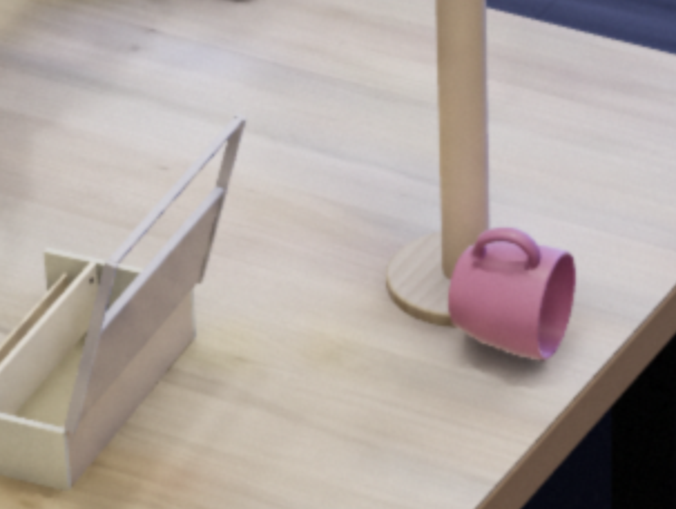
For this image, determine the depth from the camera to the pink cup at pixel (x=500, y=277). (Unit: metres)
In camera coordinates, the pink cup at pixel (x=500, y=277) has a depth of 2.46 m.

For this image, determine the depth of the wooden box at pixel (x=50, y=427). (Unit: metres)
In camera coordinates, the wooden box at pixel (x=50, y=427) has a depth of 2.38 m.

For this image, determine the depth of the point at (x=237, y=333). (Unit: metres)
In camera coordinates, the point at (x=237, y=333) has a depth of 2.53 m.

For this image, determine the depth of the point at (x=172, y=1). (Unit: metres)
In camera coordinates, the point at (x=172, y=1) has a depth of 2.88 m.

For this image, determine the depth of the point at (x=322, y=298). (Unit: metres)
In camera coordinates, the point at (x=322, y=298) has a depth of 2.56 m.

